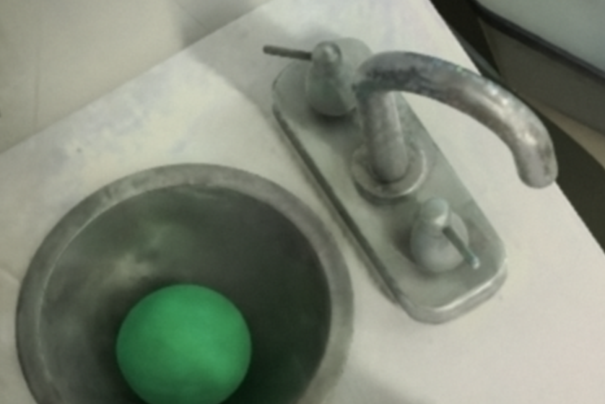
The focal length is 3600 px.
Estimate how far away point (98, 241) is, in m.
1.797
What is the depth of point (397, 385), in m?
1.743
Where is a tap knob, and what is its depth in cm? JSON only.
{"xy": [430, 238], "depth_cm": 172.1}
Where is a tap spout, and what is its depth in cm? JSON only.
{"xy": [531, 157], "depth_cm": 165.2}
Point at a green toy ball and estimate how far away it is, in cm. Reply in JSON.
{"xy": [205, 354], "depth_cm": 175.6}
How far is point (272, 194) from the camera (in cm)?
178.4
